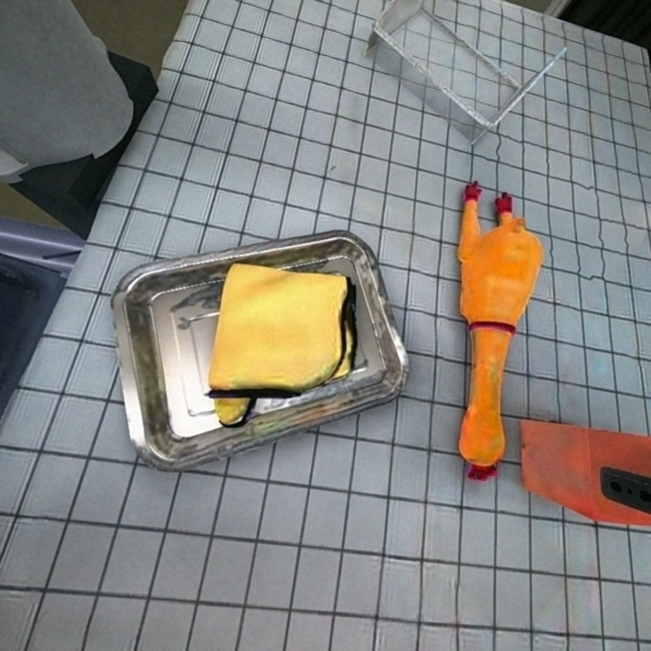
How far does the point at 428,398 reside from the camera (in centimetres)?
28.8

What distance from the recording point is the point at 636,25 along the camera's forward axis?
574mm

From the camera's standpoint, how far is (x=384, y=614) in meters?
0.241

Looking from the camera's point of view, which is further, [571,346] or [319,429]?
[571,346]

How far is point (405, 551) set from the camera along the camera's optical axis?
0.254 metres

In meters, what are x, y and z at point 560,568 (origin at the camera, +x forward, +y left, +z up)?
(0.271, -0.233, -0.241)

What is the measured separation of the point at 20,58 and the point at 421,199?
37.3 cm

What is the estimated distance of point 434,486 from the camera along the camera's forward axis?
27.0cm

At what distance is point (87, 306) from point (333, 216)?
266mm

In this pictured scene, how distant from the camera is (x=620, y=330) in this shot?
343mm

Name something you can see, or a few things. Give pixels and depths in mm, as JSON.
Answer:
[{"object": "yellow cloth", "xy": [279, 327], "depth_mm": 236}, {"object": "orange rubber chicken", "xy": [495, 258], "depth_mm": 274}, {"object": "clear plastic stand", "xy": [462, 96], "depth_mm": 386}]

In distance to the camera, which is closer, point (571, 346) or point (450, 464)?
point (450, 464)

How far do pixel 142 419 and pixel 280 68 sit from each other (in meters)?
0.441

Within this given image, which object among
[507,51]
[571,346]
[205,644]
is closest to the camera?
[205,644]

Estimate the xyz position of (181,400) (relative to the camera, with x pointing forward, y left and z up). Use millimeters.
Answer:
(252, 132, -69)

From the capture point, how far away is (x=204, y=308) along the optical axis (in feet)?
0.894

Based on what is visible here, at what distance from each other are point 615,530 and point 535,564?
103 millimetres

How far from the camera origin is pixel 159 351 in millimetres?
258
